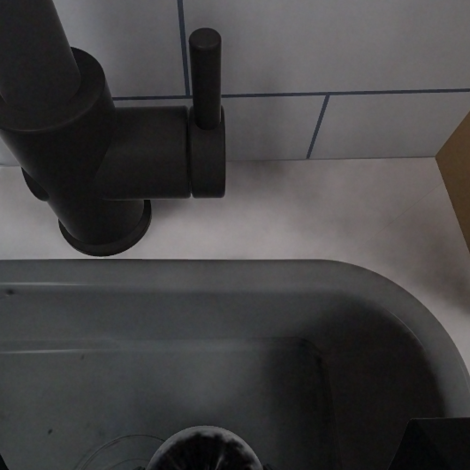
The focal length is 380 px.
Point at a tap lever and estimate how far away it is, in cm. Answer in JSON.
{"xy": [203, 52], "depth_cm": 8.6}
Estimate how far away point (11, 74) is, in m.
0.083
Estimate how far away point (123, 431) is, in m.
0.176
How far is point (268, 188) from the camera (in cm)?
16.1
